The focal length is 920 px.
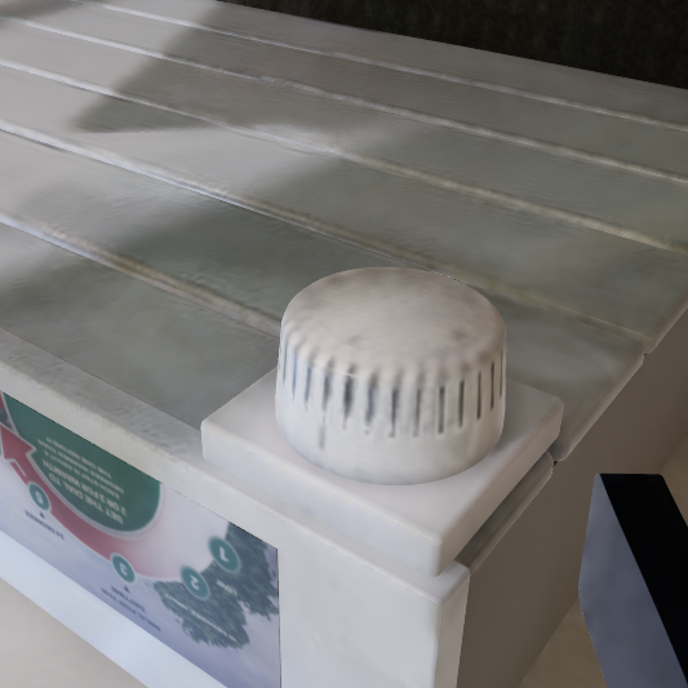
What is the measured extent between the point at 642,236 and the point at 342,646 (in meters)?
0.23

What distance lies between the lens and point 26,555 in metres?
0.36

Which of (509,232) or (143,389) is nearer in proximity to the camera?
(143,389)

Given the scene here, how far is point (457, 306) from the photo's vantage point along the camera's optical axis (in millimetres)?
250

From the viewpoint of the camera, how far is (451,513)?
0.751ft

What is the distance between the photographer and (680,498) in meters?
0.45

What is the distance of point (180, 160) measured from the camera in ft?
1.49

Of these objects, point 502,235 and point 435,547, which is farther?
point 502,235

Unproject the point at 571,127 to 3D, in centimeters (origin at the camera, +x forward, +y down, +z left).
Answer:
(50.6, -11.9, -12.4)

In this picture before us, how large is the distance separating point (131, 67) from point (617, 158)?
314mm

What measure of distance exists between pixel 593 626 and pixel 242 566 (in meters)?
0.16

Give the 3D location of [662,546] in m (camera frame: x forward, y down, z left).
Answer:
(0.105, 0.023, -0.036)

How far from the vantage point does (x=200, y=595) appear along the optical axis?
11.33 inches

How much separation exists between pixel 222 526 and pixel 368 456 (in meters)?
0.06

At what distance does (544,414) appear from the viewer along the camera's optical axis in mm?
263

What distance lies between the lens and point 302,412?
9.42 inches
